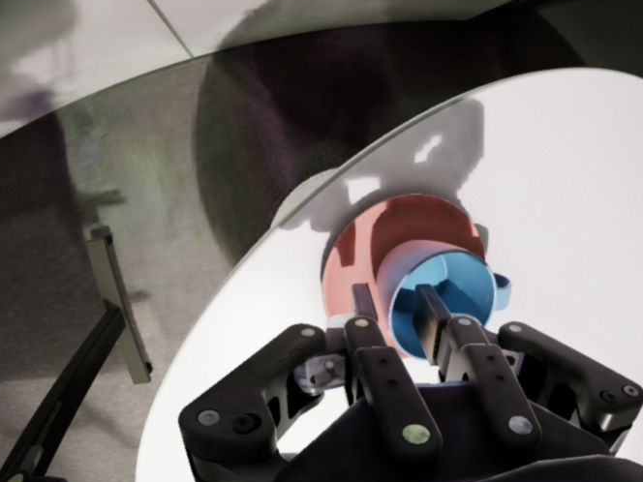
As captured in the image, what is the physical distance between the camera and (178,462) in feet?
0.723

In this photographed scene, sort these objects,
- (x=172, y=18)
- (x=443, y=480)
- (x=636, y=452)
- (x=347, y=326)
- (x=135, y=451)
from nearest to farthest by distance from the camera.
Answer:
(x=443, y=480) → (x=347, y=326) → (x=636, y=452) → (x=172, y=18) → (x=135, y=451)

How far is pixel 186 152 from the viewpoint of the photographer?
1.146 m

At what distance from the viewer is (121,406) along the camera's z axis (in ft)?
4.403

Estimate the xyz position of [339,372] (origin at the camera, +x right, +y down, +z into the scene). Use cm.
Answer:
(0.6, 4.4, 12.0)

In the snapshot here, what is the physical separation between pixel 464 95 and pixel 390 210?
7.8 cm

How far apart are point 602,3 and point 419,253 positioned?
114.3 centimetres

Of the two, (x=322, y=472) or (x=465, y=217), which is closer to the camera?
(x=322, y=472)

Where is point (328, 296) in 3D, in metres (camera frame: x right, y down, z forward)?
(0.004, 0.029, 0.196)

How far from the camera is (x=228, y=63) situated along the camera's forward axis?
1.094 meters

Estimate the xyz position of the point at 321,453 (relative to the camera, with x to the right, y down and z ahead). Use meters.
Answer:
(0.000, 0.045, 0.071)

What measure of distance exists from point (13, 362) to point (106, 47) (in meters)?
1.384

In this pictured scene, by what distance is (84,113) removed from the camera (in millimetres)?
1041

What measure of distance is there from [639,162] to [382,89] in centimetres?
107.7

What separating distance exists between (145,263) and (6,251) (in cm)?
60.8

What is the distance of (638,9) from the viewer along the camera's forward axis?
595 mm

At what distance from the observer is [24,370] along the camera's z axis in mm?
1216

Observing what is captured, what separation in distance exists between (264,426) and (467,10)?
135.1cm

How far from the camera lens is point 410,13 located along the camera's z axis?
1.039 metres

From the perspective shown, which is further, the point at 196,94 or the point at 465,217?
the point at 196,94

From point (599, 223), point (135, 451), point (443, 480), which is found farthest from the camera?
point (135, 451)

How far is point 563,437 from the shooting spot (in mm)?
69

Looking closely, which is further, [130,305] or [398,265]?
[130,305]
